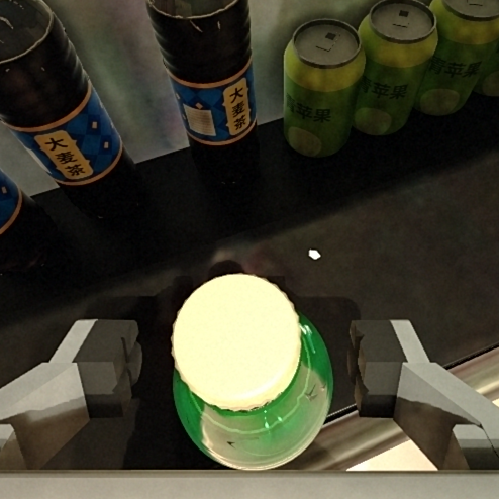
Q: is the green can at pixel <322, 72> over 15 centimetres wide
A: No.
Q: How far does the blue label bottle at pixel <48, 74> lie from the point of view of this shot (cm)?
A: 23.6
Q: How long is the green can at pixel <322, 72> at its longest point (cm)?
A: 12.0
